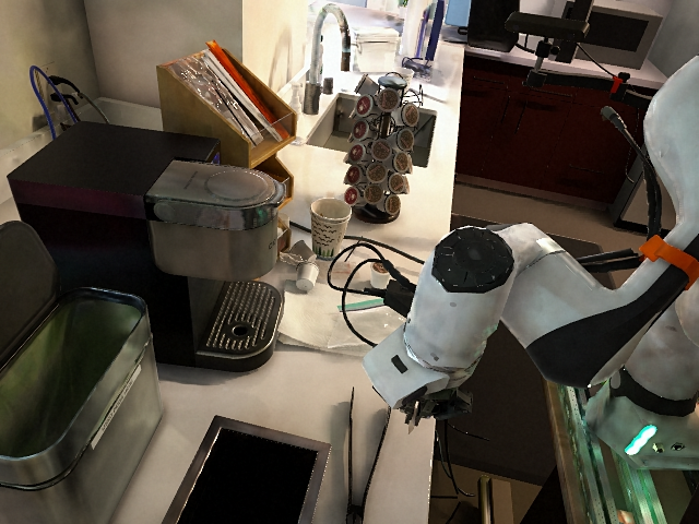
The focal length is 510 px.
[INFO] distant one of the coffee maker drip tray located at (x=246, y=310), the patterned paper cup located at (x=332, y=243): The patterned paper cup
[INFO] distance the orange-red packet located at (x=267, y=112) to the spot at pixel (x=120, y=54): 68.1 cm
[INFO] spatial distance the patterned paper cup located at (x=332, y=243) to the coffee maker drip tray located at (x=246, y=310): 26.3 cm
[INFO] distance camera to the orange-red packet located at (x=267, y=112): 95.9 cm
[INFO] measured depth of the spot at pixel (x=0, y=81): 111.2 cm
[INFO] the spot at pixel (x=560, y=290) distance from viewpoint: 47.0 cm
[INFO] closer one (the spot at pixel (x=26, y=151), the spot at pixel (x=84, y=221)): The spot at pixel (x=84, y=221)
